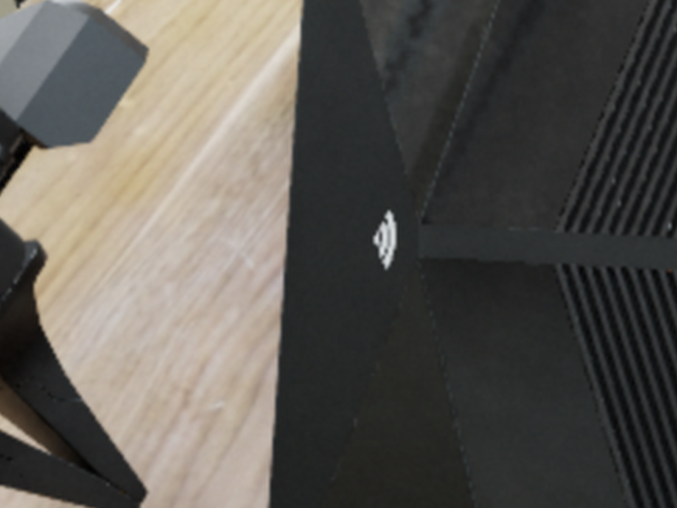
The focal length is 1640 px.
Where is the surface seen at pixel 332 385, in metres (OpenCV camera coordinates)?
(-0.001, 0.040, 0.501)

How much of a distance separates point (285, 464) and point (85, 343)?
117mm

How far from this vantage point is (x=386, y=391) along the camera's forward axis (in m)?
0.495

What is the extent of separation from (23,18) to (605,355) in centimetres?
19.8

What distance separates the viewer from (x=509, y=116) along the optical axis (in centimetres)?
50.0

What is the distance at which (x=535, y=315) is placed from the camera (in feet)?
1.620

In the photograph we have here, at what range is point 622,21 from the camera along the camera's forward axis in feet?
1.645

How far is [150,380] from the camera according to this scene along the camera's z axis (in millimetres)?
580

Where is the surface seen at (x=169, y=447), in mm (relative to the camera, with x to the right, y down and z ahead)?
(-56, 65, 564)

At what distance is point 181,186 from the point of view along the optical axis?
2.057ft

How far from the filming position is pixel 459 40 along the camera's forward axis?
1.657 feet

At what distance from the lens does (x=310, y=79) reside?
516 mm

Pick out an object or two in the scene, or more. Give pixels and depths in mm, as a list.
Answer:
- black router (546,352): 493 mm
